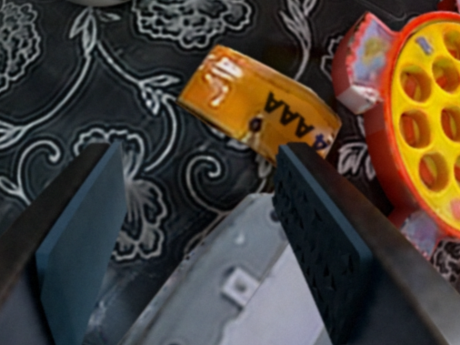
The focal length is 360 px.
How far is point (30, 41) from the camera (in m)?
0.194
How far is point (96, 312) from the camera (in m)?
0.179
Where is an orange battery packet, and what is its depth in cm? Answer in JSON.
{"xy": [232, 108], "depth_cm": 18.7}
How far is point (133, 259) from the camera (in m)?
0.183
